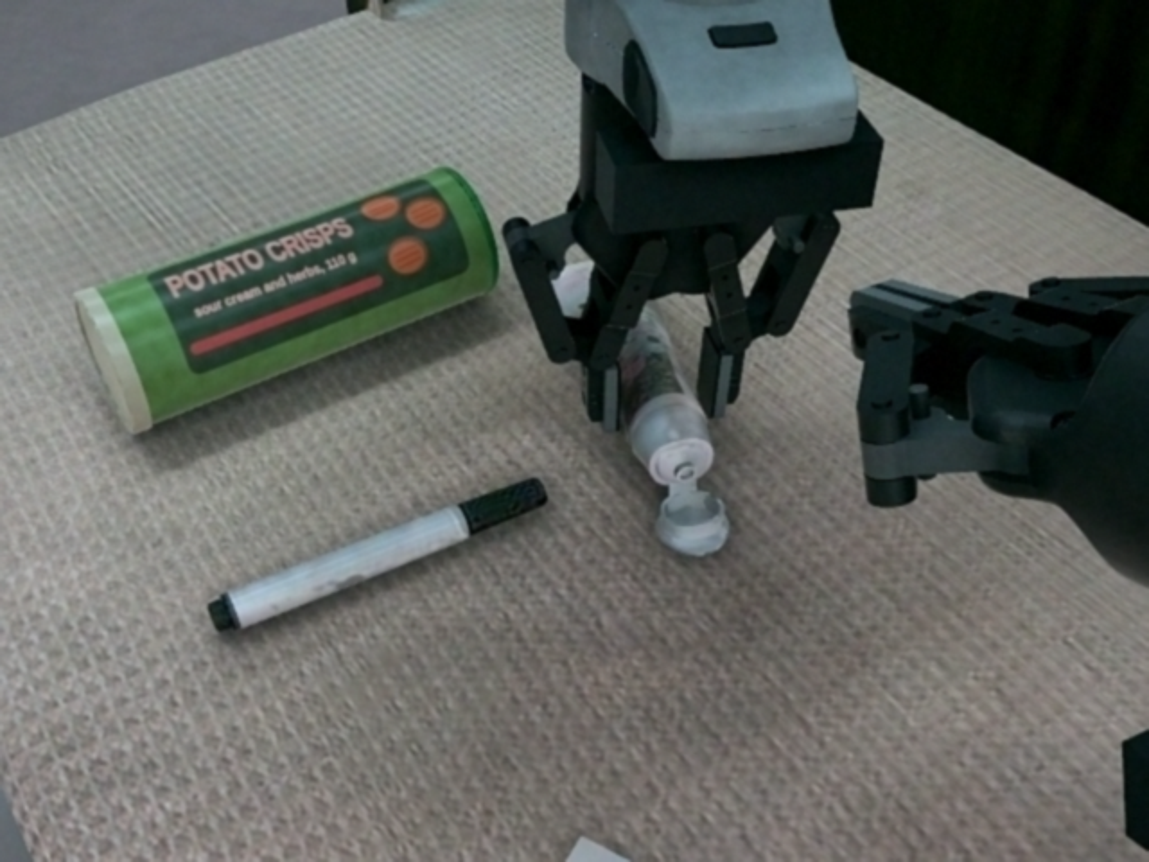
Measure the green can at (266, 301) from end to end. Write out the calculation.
Real span ≈ 17.4 cm
Edge pixels: (129, 354), (486, 217)
Span in the image = √((486 − 129)² + (354 − 217)²) = 382 px
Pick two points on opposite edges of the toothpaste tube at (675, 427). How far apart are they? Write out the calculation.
Real span ≈ 3.4 cm
Edge pixels: (628, 442), (705, 418)
Span in the image = √((705 − 628)² + (442 − 418)²) = 81 px
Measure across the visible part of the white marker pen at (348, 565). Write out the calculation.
Real span ≈ 10.8 cm
Edge pixels: (210, 619), (466, 520)
Span in the image = √((466 − 210)² + (619 − 520)²) = 274 px
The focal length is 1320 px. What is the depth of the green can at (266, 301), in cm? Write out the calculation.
Depth = focal length × real span ÷ span in the image = 1320 × 17.4 ÷ 382 = 60.1 cm
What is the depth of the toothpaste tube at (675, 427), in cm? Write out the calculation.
Depth = focal length × real span ÷ span in the image = 1320 × 3.4 ÷ 81 = 55.4 cm
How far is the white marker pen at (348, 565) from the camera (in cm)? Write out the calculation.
Depth = focal length × real span ÷ span in the image = 1320 × 10.8 ÷ 274 = 52.0 cm
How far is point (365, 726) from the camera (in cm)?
49.4
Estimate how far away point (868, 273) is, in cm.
68.8
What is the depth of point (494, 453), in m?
0.596
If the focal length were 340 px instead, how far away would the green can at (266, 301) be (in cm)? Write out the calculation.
Depth = focal length × real span ÷ span in the image = 340 × 17.4 ÷ 382 = 15.5 cm
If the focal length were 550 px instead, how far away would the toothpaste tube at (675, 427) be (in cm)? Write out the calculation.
Depth = focal length × real span ÷ span in the image = 550 × 3.4 ÷ 81 = 23.1 cm
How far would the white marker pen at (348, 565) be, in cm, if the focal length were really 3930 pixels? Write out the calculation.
Depth = focal length × real span ÷ span in the image = 3930 × 10.8 ÷ 274 = 154.9 cm
